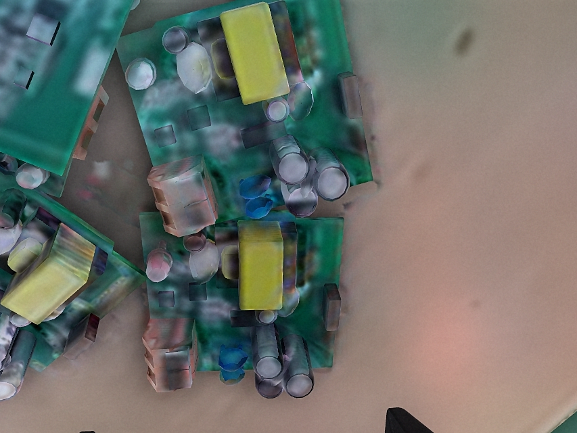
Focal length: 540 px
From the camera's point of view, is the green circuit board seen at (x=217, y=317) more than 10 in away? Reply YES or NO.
NO
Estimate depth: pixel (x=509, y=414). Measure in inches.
6.4 in
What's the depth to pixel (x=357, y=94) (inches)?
4.4 in
